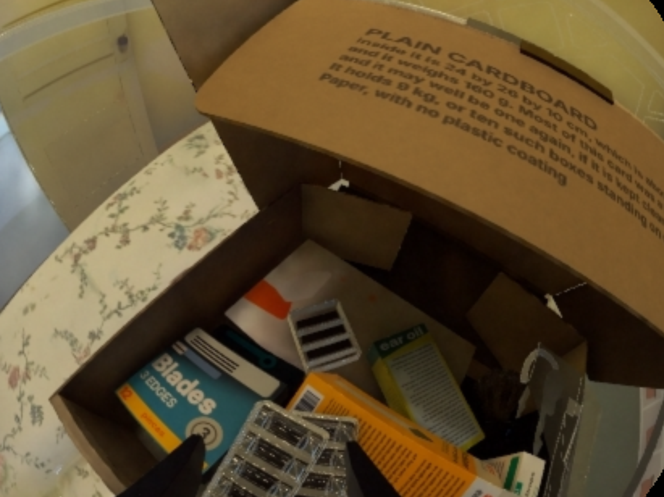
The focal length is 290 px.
Pixel (x=488, y=488) is at a depth of four inches.
The camera sees pixel (x=454, y=494) at a depth of four inches.
The actual distance between pixel (x=488, y=488) and pixel (x=535, y=192) is close to five inches.
Between the small razor cartridge pack @ (x=332, y=331) and pixel (x=432, y=279), the nearer to the camera turns out to be the small razor cartridge pack @ (x=332, y=331).
The camera is separated from pixel (x=535, y=192) by three inches.
